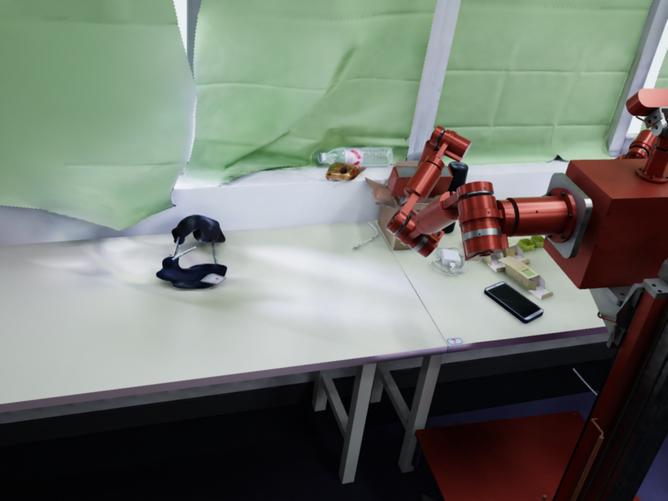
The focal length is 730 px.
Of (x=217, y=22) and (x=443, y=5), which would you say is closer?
(x=217, y=22)

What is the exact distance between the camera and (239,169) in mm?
2126

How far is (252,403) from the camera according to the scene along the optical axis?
8.360ft

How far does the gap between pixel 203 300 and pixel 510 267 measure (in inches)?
33.67

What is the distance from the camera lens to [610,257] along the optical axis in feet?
5.057

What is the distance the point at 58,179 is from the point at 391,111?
37.41 inches

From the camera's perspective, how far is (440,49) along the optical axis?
2099 millimetres

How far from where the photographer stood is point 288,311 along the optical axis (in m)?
1.849

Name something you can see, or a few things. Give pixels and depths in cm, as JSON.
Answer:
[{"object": "clear water bottle", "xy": [378, 153], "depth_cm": 221.3}, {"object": "black phone", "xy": [512, 298], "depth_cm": 197.9}, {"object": "brown snack packet", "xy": [348, 172], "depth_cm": 214.3}]

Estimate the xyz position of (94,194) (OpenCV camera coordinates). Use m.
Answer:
(-0.622, -0.144, 1.902)

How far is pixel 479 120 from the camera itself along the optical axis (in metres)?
2.336

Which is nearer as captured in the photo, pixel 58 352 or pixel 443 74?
pixel 58 352

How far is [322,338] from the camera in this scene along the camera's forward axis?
5.825ft

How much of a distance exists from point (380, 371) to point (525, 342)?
0.764 meters

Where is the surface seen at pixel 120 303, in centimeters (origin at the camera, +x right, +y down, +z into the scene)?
(-52.5, 13.0, 180.2)

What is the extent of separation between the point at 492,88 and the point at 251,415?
53.38 inches

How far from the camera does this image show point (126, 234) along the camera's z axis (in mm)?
2039

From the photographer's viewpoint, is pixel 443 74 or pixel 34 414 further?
pixel 34 414
